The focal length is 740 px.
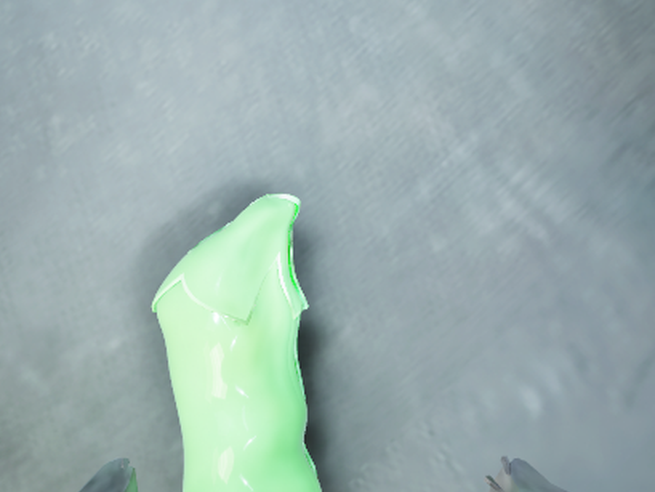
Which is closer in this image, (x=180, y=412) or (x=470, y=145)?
(x=180, y=412)

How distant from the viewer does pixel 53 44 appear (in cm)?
17.2

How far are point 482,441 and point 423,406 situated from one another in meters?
0.02

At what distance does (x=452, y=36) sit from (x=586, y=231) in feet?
0.18

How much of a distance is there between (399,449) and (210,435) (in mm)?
56

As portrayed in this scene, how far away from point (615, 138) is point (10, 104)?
5.62 inches

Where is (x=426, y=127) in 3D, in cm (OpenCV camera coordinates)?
(2.3, -2.8, 17.8)

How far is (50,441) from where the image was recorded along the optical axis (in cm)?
17.3

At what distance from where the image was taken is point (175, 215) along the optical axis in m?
0.17

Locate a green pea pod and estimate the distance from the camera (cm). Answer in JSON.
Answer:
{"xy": [255, 302], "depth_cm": 14.3}

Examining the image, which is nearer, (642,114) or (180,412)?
(180,412)

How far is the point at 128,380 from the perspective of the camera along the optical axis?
0.571 feet

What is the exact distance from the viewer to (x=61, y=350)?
6.80 inches

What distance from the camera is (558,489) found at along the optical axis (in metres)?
0.11

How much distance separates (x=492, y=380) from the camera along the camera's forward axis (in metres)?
0.18

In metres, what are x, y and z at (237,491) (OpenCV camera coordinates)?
(-0.017, 0.048, 0.140)

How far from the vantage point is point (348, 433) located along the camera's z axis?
17.8 centimetres

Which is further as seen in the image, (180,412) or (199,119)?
(199,119)
